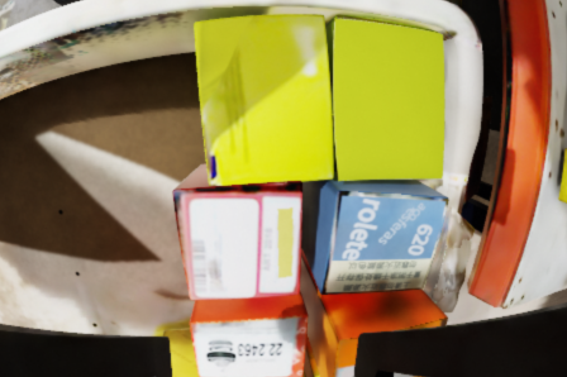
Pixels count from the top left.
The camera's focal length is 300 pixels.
Operator: fingertips to pixel (133, 315) under 10 cm? Write 1 for yes and 0 for no.
Robot: 0
Operator: Robot, is the lime green box near (272, 142) under 5 cm from your finger tips? Write 1 for yes and 0 for no.
Robot: 0
Operator: hand lined up w/ pixel (224, 273) to within 0.9 cm? Write 1 for yes and 0 for no.
Robot: 0
